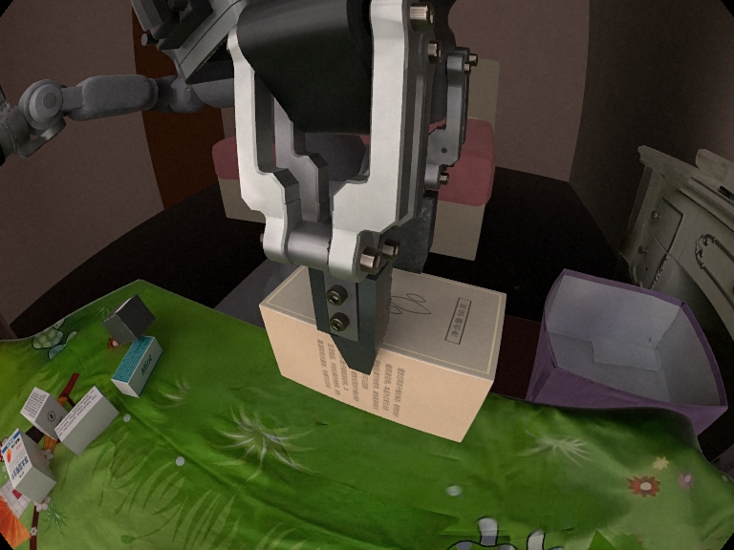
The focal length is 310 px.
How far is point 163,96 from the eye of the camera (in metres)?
0.470

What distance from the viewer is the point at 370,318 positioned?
3.26 inches

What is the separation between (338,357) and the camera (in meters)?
0.117

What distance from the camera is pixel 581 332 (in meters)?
0.469

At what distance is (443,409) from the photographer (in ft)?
0.356

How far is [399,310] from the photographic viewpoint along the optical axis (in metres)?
0.118

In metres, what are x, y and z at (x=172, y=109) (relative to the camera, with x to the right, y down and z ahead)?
(-0.455, -0.388, 0.550)

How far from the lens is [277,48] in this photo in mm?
41

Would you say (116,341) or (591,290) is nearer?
(116,341)

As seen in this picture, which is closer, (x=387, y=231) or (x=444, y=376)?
(x=387, y=231)

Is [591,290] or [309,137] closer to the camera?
[591,290]

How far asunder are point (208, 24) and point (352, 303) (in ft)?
0.321

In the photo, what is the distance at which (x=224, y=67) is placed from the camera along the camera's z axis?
0.282ft

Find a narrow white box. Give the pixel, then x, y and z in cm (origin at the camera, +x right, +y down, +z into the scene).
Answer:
[72, 433], at (-28.2, 15.2, 17.0)

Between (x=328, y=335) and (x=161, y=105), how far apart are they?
677 mm

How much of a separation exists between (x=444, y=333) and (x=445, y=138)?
0.235ft

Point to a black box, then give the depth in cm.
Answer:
(137, 318), 27.7 cm

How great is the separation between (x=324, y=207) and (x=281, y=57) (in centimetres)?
3.8

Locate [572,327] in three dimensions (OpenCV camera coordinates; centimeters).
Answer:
(37.7, 9.7, 47.3)
